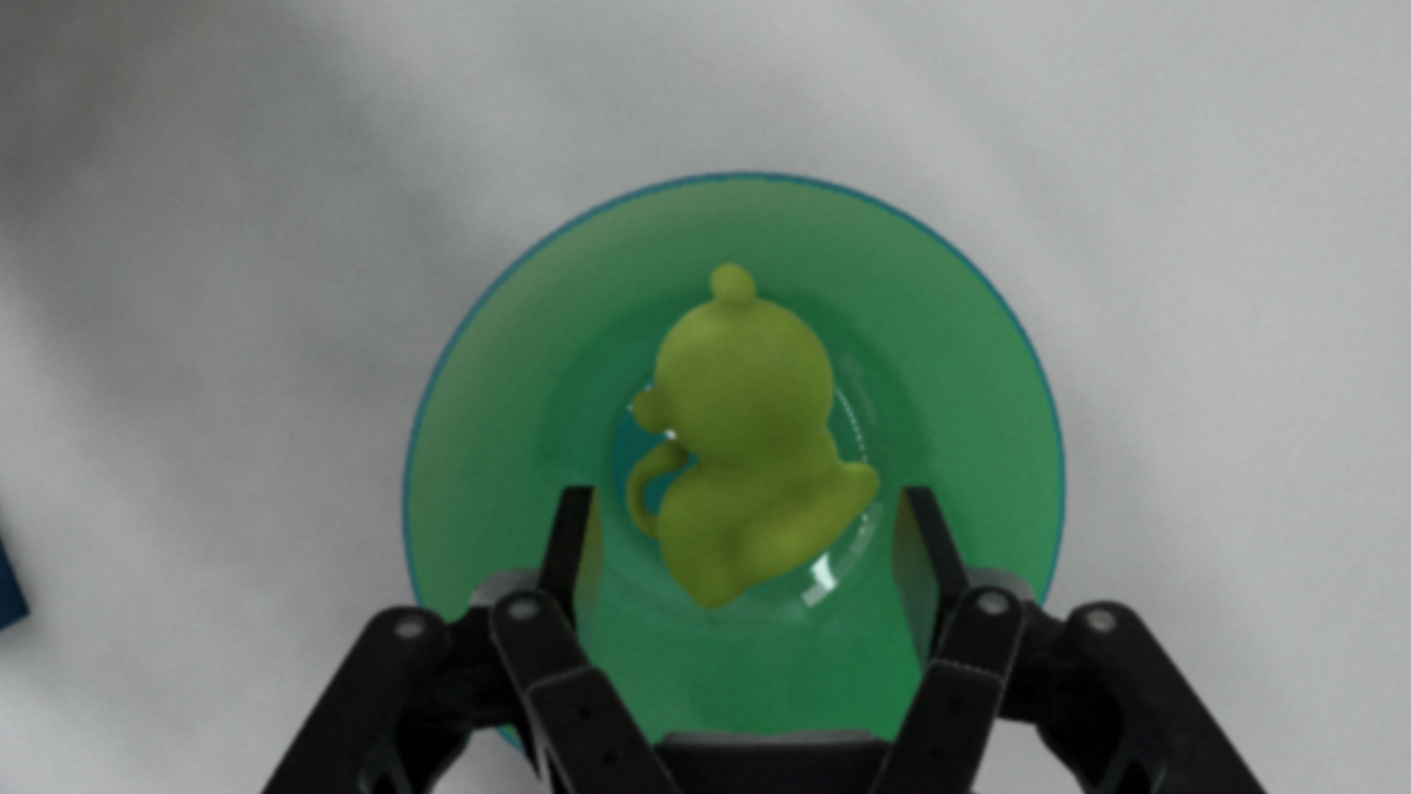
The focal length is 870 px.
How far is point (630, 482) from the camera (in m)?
0.252
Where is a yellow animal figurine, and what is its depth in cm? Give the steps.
Pixel: (744, 501)
Edges: (656, 369), (829, 542)
Size in pixels = sqrt((829 - 656)**2 + (542 - 369)**2) = 245 px
Real size ~ 6.7 cm
Depth = focal length * real size / size in pixels = 870 * 6.7 / 245 = 23.8 cm
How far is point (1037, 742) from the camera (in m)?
0.287
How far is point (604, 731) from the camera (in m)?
0.107
